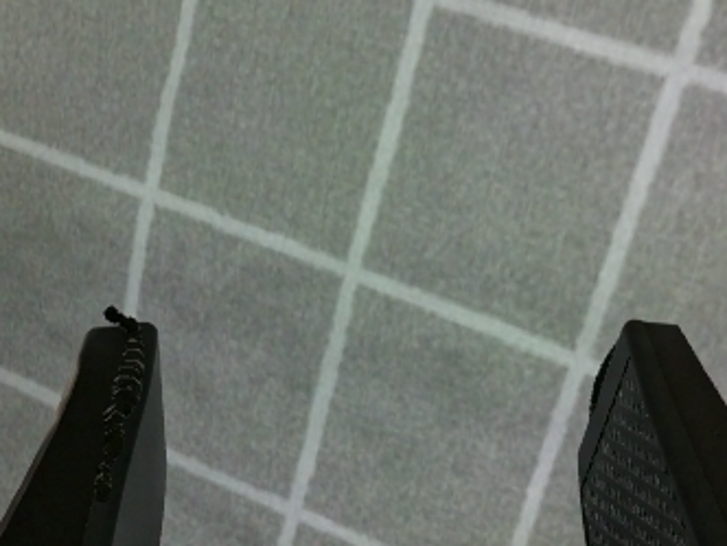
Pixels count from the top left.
sensor-to-pixel (226,305) distance (centimeters):
23.2
pixel (443,380) distance from viewpoint (centimeters):
22.0
distance between pixel (226,305) and pixel (257,393) (centimeters):
1.7
greater camera distance (pixel (239,222), pixel (121,343)):
pixel (239,222)
distance camera to pixel (101,222) (centimeters):
23.7
